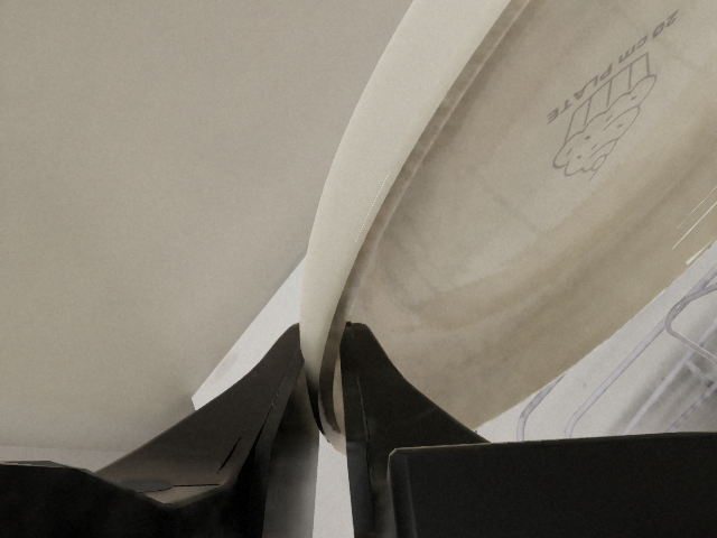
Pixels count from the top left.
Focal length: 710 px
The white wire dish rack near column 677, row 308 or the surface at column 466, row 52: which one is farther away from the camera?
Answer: the white wire dish rack near column 677, row 308
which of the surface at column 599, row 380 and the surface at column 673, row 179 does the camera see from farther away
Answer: the surface at column 599, row 380
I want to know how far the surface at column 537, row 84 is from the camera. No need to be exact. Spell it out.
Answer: five inches
